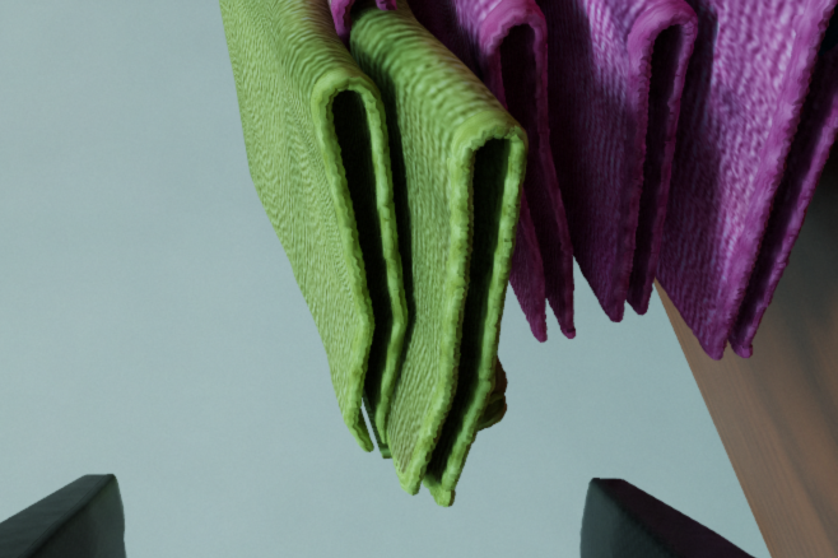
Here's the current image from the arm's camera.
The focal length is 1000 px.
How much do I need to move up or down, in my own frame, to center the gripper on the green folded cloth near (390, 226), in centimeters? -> up by 2.7 centimeters
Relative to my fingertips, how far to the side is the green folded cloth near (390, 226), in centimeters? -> right by 0.7 centimeters
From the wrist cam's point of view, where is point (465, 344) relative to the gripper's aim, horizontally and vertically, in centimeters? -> right by 2.1 centimeters / up by 0.4 centimeters
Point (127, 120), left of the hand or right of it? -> left
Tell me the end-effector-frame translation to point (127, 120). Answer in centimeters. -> left by 9.7 centimeters / down by 2.4 centimeters / forward by 31.4 centimeters
